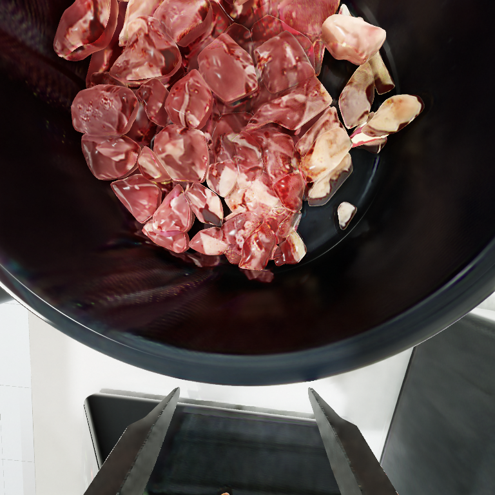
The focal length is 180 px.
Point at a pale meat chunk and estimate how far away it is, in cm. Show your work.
Location: (323, 160)
Endpoints: (303, 175), (346, 133)
Span in pixels = √((346 − 303)² + (175 − 133)²) = 60 px
Actual span ≈ 5.5 cm
Depth = focal length × actual span ÷ span in pixels = 180 × 5.5 ÷ 60 = 16.5 cm
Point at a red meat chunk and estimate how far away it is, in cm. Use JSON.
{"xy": [98, 28], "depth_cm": 13.7}
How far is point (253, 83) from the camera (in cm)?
15.9
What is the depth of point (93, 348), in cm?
10.9
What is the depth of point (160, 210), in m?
0.179
